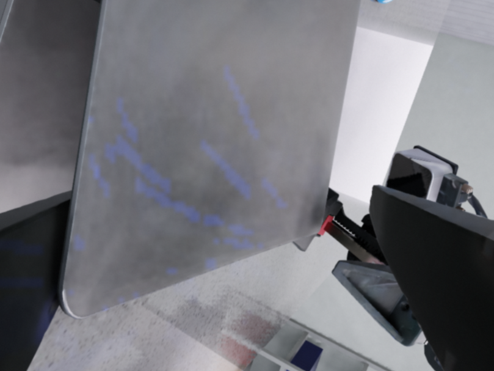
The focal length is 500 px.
What's the forward offset of point (72,103) from the fingertips along the tool axis? Tell me briefly.
Answer: 27 mm more.
With a tolerance of 30 mm, is the gripper pointed at point (49,60)?
Answer: No
Give the straight-line distance between point (292,212) and the tool tip. Tell me briefly.
Answer: Approximately 163 mm.
For point (72,103), what's the left/right correction for the gripper? Tell me briefly.
Answer: 54 mm left, more or less.
Is point (49,60) beyond where the jaws end up after a 31 mm advance along their pointing direction?
Answer: No
